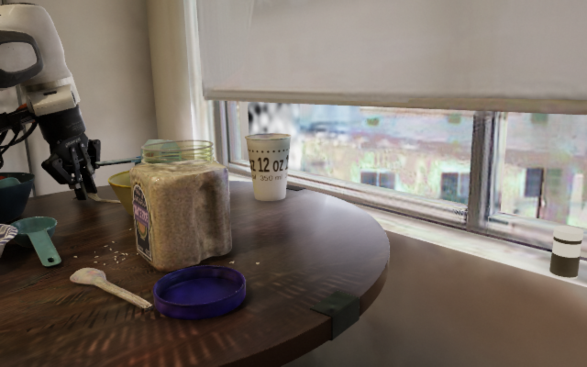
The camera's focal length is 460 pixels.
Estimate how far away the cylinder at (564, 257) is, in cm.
97.3
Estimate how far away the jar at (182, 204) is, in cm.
59.4
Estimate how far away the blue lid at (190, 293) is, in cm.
46.5
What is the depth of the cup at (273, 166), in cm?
88.3
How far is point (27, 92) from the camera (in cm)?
79.8
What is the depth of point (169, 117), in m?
2.197
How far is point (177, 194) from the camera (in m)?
0.553
